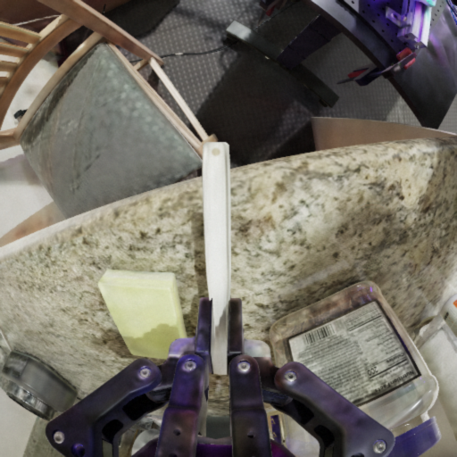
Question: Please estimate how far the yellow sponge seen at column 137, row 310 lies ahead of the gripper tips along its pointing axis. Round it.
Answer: approximately 0.04 m

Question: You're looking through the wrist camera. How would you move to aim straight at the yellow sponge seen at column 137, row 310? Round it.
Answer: 0.08 m to the left and 0.05 m down

